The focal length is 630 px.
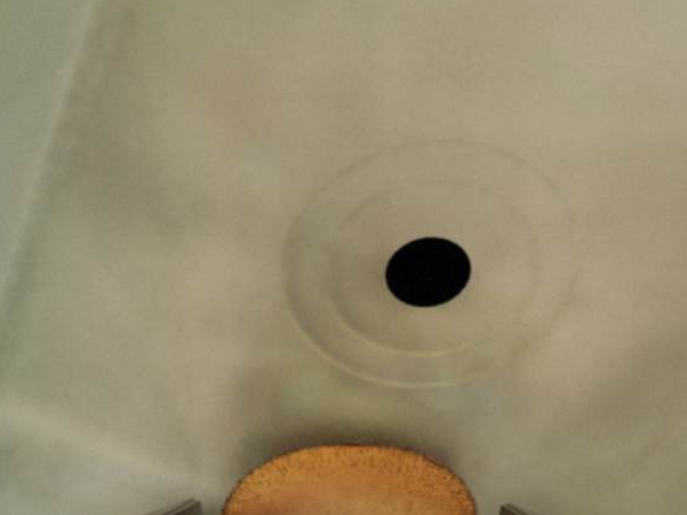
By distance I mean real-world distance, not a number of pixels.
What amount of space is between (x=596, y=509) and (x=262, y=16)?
0.149 metres

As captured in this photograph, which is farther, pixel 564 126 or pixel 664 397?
pixel 664 397

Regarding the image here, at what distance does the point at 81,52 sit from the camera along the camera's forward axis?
10.6cm

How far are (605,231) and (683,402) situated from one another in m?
0.055

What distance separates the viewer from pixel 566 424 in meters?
0.156

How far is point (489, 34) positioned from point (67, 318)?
0.344ft

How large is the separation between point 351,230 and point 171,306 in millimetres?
43

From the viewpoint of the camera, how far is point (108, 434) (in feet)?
0.513

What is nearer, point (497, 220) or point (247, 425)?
point (497, 220)

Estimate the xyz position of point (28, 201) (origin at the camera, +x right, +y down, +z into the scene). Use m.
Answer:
(-0.059, -0.011, 0.118)

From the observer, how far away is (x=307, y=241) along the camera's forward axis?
0.131 meters

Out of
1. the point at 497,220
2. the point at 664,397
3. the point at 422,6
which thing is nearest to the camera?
the point at 422,6

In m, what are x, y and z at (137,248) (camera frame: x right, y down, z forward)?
(-0.043, -0.002, 0.130)

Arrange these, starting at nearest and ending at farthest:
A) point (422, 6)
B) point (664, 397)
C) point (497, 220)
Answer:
point (422, 6) → point (497, 220) → point (664, 397)

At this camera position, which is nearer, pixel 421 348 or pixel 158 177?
pixel 158 177

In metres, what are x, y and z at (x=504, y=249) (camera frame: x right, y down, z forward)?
(0.034, -0.002, 0.133)

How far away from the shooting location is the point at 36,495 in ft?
0.511

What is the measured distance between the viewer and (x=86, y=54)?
10.8 centimetres

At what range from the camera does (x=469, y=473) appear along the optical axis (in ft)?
0.540

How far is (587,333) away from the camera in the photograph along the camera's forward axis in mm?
142

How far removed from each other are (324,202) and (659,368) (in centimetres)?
8.9

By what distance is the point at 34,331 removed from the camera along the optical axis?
140 mm
